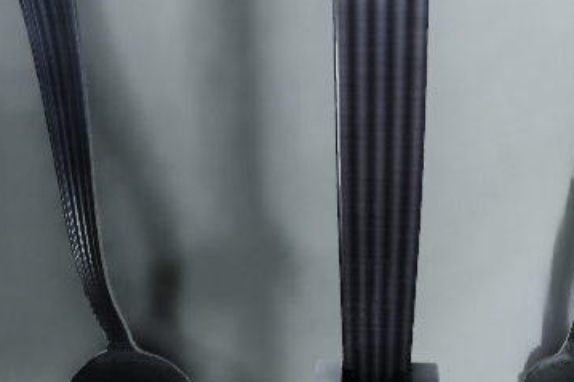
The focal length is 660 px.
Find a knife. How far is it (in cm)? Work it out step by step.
Pixel: (363, 104)
Edges: (335, 148), (423, 148)
Size in pixels = 423 - 335 = 88 px
Physical size ~ 1.3 cm
Depth = focal length * physical size / size in pixels = 660 * 1.3 / 88 = 9.8 cm
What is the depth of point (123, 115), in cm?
15.8
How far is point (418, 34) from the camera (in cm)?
8.6
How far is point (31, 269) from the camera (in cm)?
17.9
